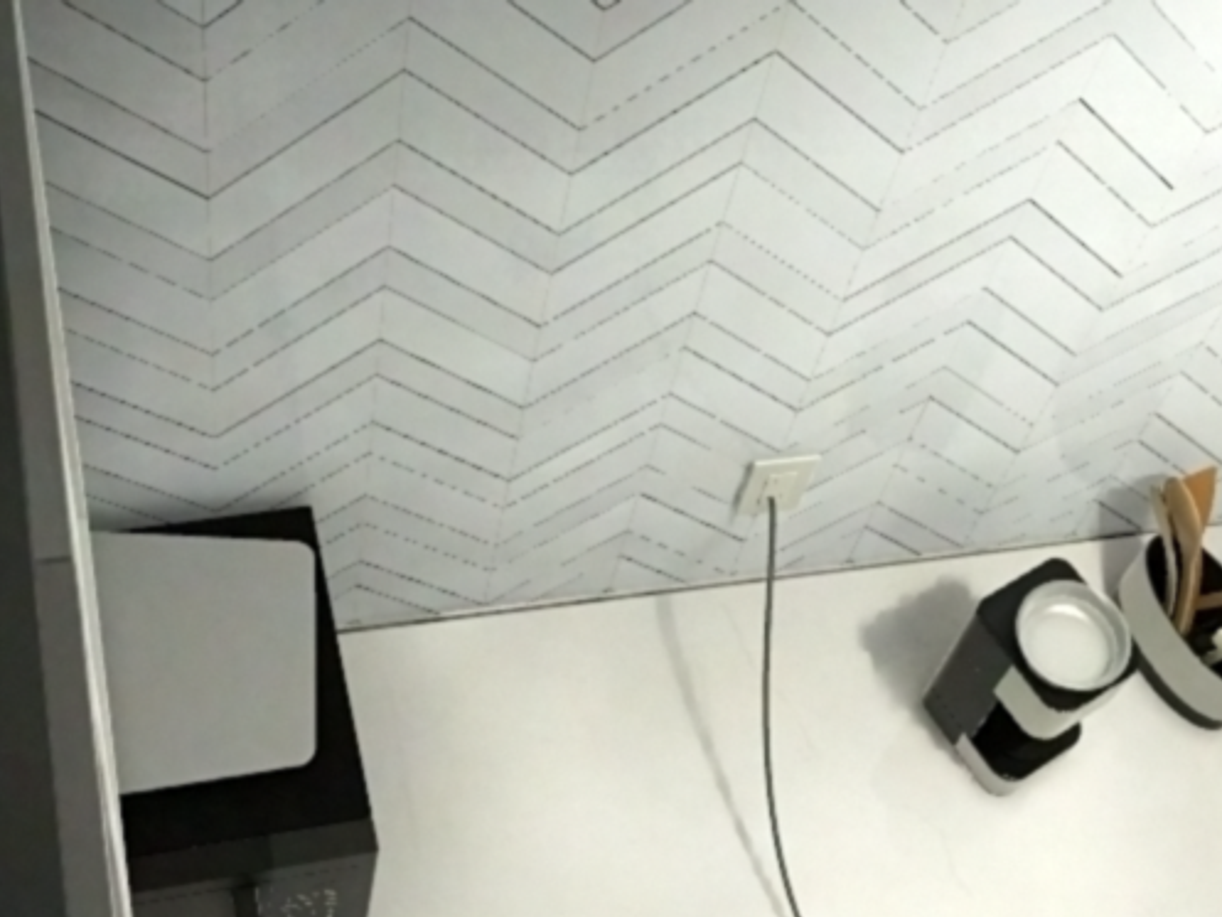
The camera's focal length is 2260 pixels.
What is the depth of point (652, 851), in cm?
253.3
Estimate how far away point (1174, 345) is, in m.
2.439
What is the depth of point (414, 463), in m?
2.282
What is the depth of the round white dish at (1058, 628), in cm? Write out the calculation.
True size ≈ 12.1 cm
Opposite edges: (1018, 635), (1131, 635)
Size in pixels = 1131 - 1018 = 113 px
Depth = focal length · true size / size in pixels = 2260 · 12.1 / 113 = 242.0 cm
